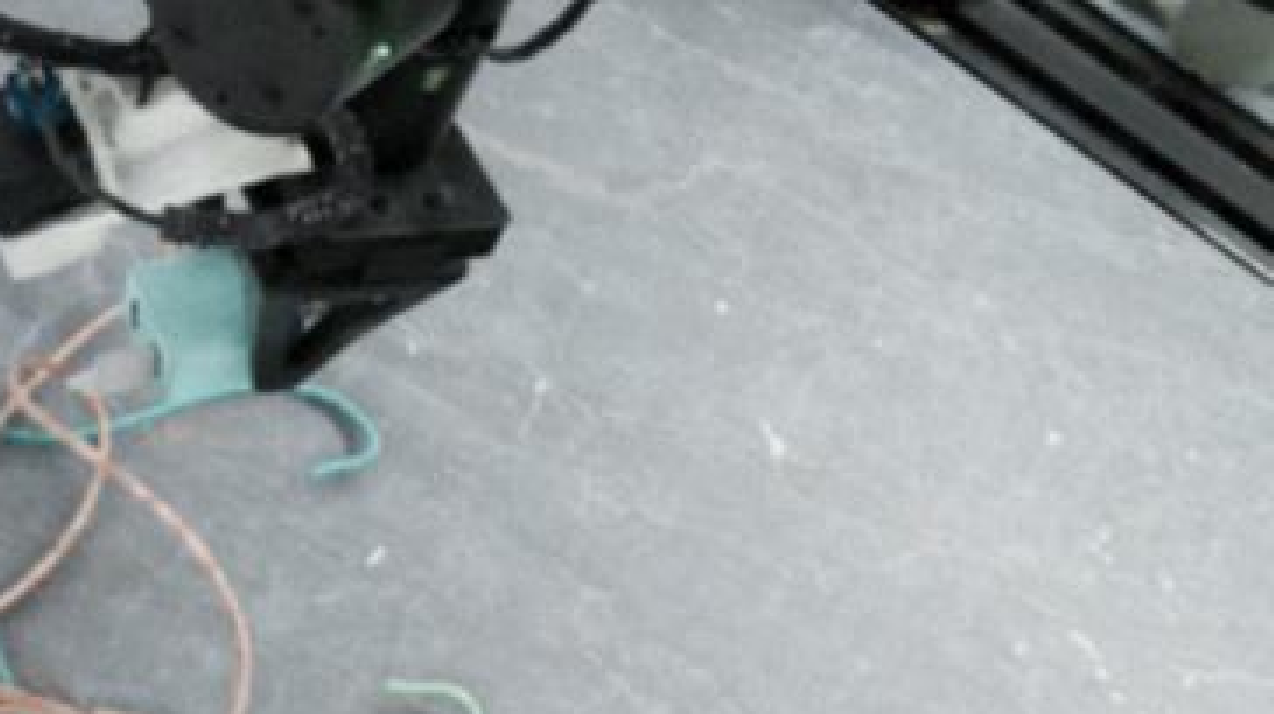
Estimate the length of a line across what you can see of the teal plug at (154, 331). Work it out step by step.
Real span ≈ 4.1 cm
Opposite edges: (149, 262), (159, 394)
Span in the image = √((159 - 149)² + (394 - 262)²) = 132 px
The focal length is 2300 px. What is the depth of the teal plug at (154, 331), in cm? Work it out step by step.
Depth = focal length · real span / span in the image = 2300 · 4.1 / 132 = 71.4 cm
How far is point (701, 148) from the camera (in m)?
0.892
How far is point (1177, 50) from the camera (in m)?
0.926
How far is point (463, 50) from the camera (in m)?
0.628
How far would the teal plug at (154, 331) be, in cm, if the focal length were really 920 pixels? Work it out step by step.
Depth = focal length · real span / span in the image = 920 · 4.1 / 132 = 28.6 cm
